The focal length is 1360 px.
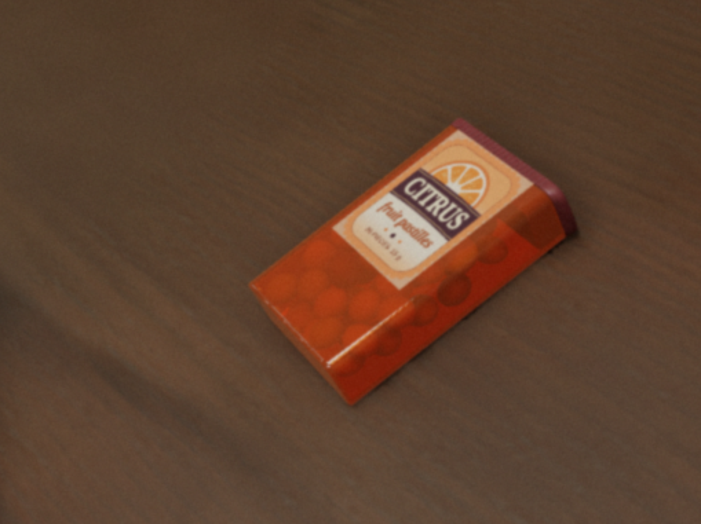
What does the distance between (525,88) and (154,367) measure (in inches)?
4.42

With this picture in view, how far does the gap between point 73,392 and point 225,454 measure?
0.05 metres

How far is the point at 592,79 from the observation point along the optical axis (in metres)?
0.33

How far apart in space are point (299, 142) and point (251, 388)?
7.8cm

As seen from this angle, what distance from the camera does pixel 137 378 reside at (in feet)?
1.05

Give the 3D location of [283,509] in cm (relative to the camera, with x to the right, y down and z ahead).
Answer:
(-1.4, 5.1, 28.0)

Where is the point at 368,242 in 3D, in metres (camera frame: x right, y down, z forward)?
(0.004, -0.004, 0.299)

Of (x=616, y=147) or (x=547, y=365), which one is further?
(x=616, y=147)

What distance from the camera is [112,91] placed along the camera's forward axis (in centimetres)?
40.1

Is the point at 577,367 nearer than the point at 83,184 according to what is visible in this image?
Yes

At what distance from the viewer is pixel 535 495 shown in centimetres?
26.1

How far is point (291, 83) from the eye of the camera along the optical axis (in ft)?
1.22

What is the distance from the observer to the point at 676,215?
0.29 metres

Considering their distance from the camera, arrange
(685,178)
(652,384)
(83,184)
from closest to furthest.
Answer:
(652,384) < (685,178) < (83,184)

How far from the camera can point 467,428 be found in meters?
0.28

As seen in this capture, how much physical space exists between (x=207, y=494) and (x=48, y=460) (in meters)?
0.05

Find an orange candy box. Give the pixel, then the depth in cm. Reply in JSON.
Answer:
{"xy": [372, 277], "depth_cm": 29.2}

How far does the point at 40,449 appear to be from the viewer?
31.7 centimetres
